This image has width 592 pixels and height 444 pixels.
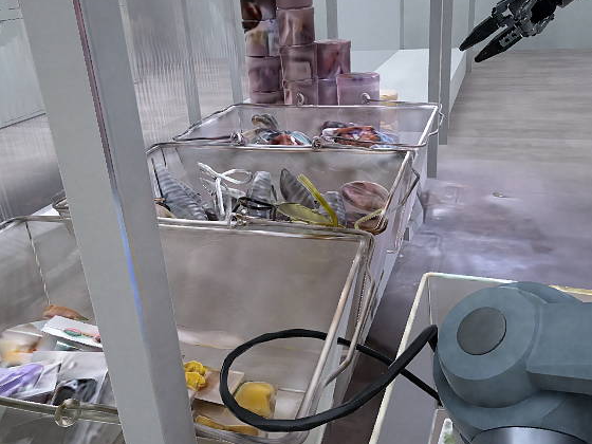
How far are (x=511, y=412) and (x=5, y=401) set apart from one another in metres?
0.276

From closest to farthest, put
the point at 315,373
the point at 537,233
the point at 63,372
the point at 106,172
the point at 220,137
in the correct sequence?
the point at 106,172
the point at 315,373
the point at 63,372
the point at 220,137
the point at 537,233

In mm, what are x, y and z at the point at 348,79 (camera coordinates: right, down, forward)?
(91, -248, 983)

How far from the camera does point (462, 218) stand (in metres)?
1.187

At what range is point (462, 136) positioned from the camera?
5.682 feet

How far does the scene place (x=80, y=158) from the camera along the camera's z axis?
214mm

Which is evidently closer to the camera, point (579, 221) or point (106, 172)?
point (106, 172)

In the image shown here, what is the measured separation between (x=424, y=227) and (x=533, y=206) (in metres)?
0.257

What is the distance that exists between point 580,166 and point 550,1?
0.823 m

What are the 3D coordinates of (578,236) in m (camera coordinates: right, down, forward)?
(0.534, 0.027, 1.077)

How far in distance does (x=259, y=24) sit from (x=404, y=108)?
0.976 feet

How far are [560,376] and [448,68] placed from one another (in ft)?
4.785

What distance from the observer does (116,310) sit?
241 millimetres

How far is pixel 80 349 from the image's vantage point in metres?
0.519

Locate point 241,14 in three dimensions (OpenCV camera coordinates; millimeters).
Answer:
(-98, -374, 1010)

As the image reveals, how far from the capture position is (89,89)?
0.200 meters

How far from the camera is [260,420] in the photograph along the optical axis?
266mm

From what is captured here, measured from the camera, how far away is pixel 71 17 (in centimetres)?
19.0

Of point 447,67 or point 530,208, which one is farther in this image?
point 447,67

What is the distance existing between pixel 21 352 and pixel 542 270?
0.813 meters

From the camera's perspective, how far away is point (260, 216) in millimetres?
688

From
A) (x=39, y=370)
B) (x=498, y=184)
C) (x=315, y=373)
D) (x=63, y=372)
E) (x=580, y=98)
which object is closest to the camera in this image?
(x=315, y=373)
